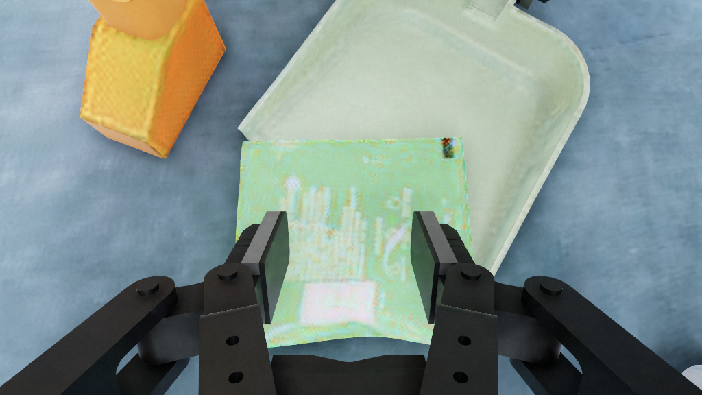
Prompt: To get my fingers lined up with the orange block, which way and how far do I move sideways?
Response: left by 80 millimeters

Prompt: Estimate how much forward motion is left before the fingertips come level with the orange block.
Response: 33 millimeters

Prompt: how much the gripper must go left-right, up-down and front-back for touching the spot at <22, 111>?
Response: left by 153 millimeters, up by 36 millimeters, forward by 58 millimeters

